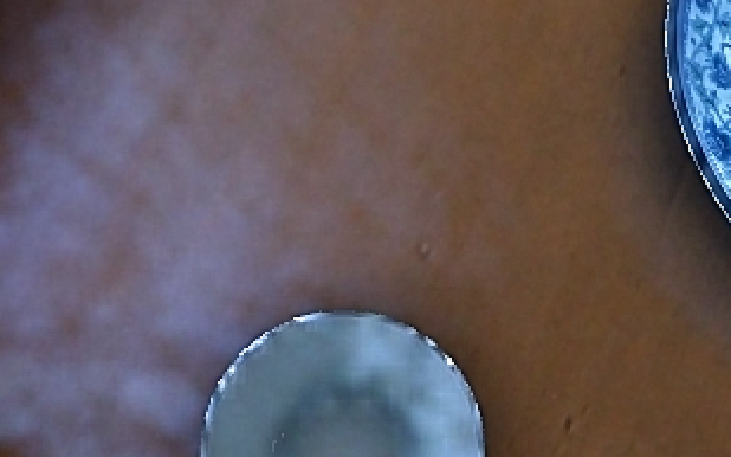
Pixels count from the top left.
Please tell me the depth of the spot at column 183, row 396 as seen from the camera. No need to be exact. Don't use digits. Seven inches
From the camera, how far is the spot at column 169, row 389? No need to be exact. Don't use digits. Seven inches
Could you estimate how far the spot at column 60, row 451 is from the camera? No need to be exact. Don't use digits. Seven inches
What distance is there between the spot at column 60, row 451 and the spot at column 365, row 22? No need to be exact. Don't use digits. Six inches
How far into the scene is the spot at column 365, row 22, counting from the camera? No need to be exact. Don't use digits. Nine inches
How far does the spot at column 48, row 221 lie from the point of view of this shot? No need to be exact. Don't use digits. Eight inches
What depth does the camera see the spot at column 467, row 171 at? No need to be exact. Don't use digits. Eight inches
